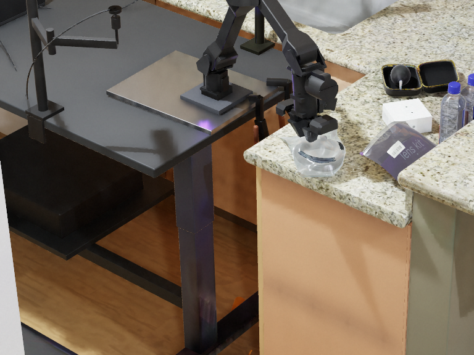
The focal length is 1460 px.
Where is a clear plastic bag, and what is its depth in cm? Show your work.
Pixel: (319, 151)
Opposite edges: (293, 158), (345, 151)
Size in pixels = √((345 − 293)² + (158 − 151)²) = 52 px
Actual size ≈ 13.0 cm
Depth = focal length × actual size / size in pixels = 1460 × 13.0 / 52 = 365.0 cm
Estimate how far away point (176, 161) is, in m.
3.745
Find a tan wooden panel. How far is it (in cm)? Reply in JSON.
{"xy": [259, 215], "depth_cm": 381.2}
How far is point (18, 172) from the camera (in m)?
4.562
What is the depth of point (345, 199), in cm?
353.2
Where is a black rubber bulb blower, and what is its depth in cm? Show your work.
Pixel: (397, 72)
Opposite edges: (393, 82), (407, 68)
Size in pixels = √((407 − 393)² + (82 − 68)²) = 20 px
Actual size ≈ 5.6 cm
Depth = focal length × actual size / size in pixels = 1460 × 5.6 / 20 = 408.8 cm
